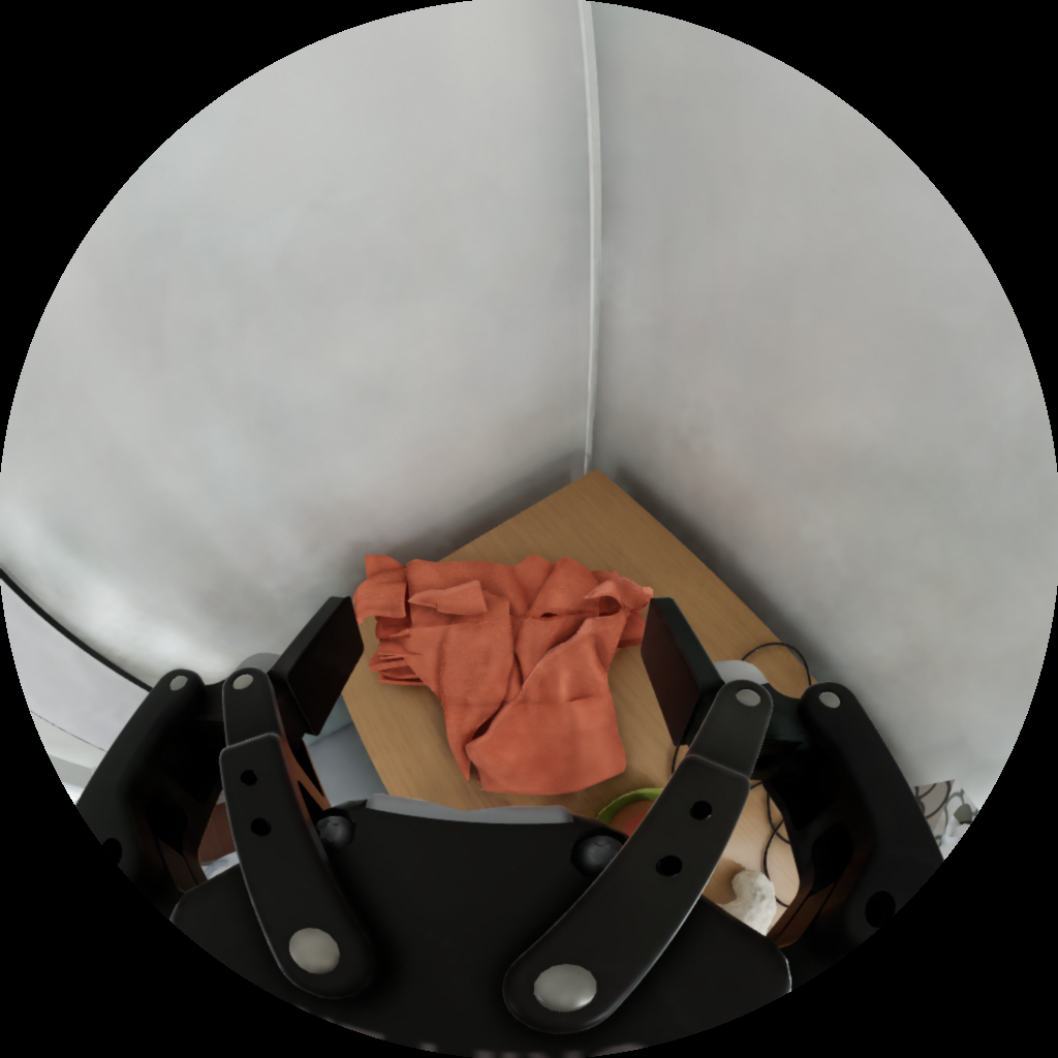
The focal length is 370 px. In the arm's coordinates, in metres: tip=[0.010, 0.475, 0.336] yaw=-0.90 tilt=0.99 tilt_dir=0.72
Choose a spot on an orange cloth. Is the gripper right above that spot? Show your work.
Orange cloth: pixel (551, 646)
Spot straight below the gripper: (540, 710)
Offset right in the picture ≈ 0.012 m
Offset up in the picture ≈ 0.052 m
Picture right, in the arm's axes = (cos(yaw), sin(yaw)) = (cos(-0.90), sin(-0.90)) = (0.622, -0.783)
Picture up, in the arm's axes = (-sin(yaw), cos(yaw)) = (0.783, 0.622)
Move = offset right * picture right + offset up * picture up = 0.012 * (0.622, -0.783) + 0.052 * (0.783, 0.622) = (0.048, 0.023) m
Target = tip + move = (0.010, 0.475) + (0.048, 0.023) = (0.058, 0.498) m
Distance to move = sqrt(0.048^2 + 0.023^2) = 0.053 m
Lined up (within 0.02 m)? 0.053 >= 0.02, so no
